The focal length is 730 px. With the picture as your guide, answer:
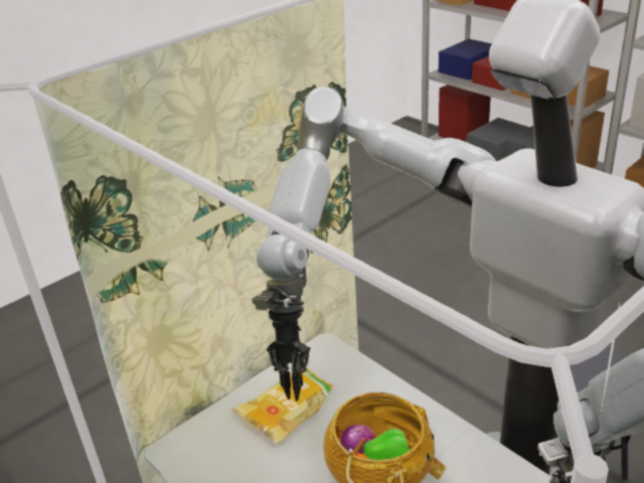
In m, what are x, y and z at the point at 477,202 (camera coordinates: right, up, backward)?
(0.313, 0.078, -1.469)

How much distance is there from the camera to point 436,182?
5.111 feet

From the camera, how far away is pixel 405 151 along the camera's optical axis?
156.6 centimetres

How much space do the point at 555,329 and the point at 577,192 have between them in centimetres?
29.6

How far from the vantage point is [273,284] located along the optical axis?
147.9 centimetres

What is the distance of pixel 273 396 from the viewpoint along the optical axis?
71.38 inches

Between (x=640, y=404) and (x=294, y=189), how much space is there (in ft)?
2.519

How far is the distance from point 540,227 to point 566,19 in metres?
0.383

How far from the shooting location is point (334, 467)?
1535 millimetres

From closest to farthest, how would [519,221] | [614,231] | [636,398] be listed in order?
[636,398]
[614,231]
[519,221]

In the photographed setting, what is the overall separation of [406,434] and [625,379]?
671 mm

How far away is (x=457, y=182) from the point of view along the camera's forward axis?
1.537m

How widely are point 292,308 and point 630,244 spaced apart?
65.0 cm

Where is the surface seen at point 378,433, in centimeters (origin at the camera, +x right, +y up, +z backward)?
(13.3, -45.0, -171.2)

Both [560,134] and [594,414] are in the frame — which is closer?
[594,414]

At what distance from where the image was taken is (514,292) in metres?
1.522

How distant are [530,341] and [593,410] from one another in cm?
33.4

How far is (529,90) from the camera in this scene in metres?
1.269

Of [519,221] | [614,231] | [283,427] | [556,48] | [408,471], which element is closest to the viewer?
[556,48]

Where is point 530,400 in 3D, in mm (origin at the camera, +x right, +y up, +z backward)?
(474, -362, -1658)

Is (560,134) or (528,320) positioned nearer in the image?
(560,134)

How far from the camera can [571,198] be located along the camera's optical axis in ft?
4.399
